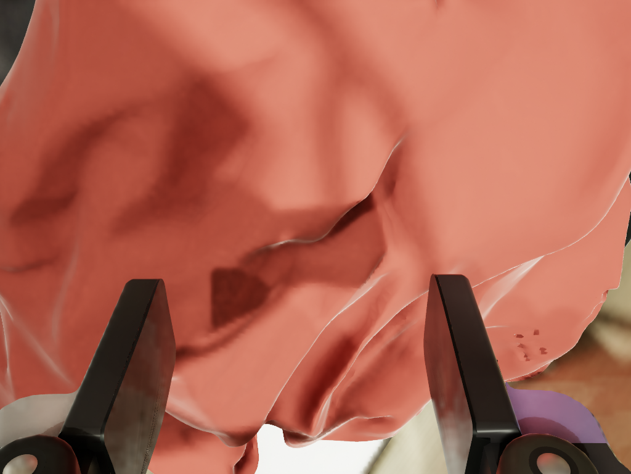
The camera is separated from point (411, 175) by 15 centimeters.
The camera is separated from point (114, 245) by 15 centimeters.
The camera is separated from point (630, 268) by 27 centimeters.
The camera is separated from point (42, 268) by 17 centimeters.
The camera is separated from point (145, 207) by 14 centimeters.
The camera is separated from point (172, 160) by 13 centimeters.
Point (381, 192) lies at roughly 16 centimeters from the camera.
